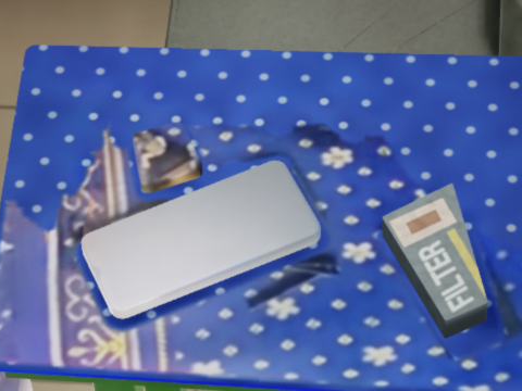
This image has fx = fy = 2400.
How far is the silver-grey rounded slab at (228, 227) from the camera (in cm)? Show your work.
Actual span: about 15.7 cm
Endpoints: (95, 280), (304, 197)
Apparent span = sqrt((304 - 95)^2 + (280 - 197)^2) = 225 px
Depth = focal length * actual span / apparent span = 2400 * 15.7 / 225 = 167.5 cm
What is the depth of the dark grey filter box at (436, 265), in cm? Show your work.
Actual span: about 4.8 cm
Endpoints: (408, 278), (473, 250)
Apparent span = sqrt((473 - 408)^2 + (278 - 250)^2) = 71 px
Depth = focal length * actual span / apparent span = 2400 * 4.8 / 71 = 162.3 cm
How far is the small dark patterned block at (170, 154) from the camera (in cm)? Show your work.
Actual span: about 4.2 cm
Endpoints: (137, 164), (194, 148)
Apparent span = sqrt((194 - 137)^2 + (164 - 148)^2) = 59 px
Depth = focal length * actual span / apparent span = 2400 * 4.2 / 59 = 170.8 cm
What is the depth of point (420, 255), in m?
1.611
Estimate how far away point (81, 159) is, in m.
1.707
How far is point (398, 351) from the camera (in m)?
1.593
